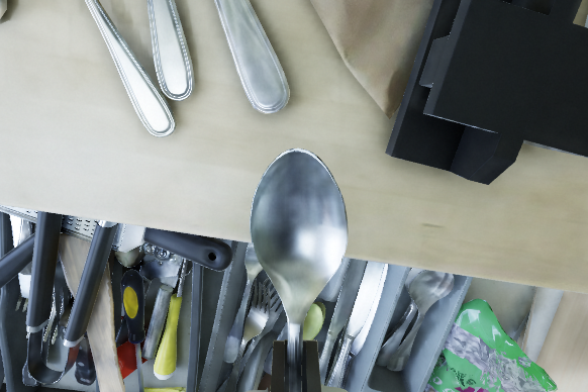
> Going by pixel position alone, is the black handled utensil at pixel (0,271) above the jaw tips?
Yes.
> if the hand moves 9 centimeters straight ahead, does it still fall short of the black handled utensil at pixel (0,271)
Yes
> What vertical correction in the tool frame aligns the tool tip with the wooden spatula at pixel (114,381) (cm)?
18.4 centimeters down in the tool frame.
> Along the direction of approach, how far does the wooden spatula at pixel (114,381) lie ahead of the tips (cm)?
Close to 20.4 centimeters.
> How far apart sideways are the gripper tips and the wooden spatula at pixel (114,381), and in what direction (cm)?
Close to 19.4 centimeters to the left.
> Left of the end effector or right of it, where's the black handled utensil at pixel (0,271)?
Left, that's it.
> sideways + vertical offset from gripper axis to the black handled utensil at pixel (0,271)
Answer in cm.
Go 30.9 centimeters to the left and 6.2 centimeters down.
